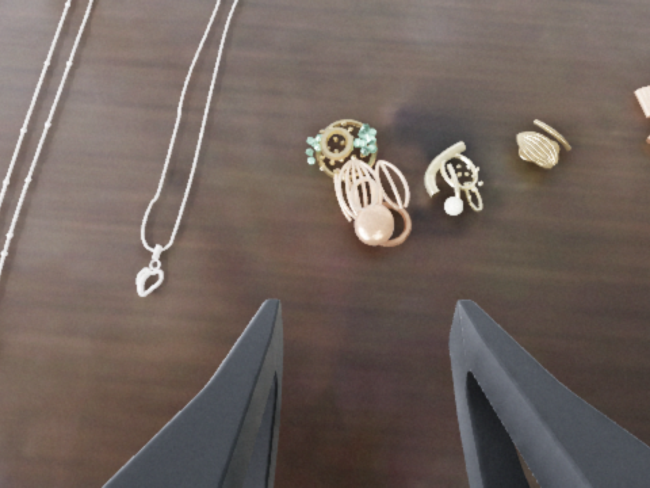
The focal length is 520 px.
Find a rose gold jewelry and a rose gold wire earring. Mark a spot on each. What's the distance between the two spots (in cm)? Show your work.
Rose gold jewelry: at (373, 233), depth ≈ 20.1 cm
Rose gold wire earring: at (377, 193), depth ≈ 20.7 cm
Gap across the image ≈ 1.7 cm
Depth gap = 20.7 - 20.1 = 0.6 cm
Distance = sqrt(gap across the image^2 + depth gap^2) = sqrt(1.7^2 + 0.6^2) = 1.8 cm
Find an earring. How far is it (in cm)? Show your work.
Pixel: (316, 143)
Opposite edges: (318, 161), (376, 132)
Apparent size = sqrt((376 - 318)^2 + (161 - 132)^2) = 65 px
Physical size ≈ 2.7 cm
Depth = focal length * physical size / apparent size = 520 * 2.7 / 65 = 21.6 cm
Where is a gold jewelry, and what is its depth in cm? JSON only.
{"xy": [457, 202], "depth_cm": 20.8}
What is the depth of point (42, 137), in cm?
22.2
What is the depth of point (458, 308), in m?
0.11
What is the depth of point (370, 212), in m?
0.20
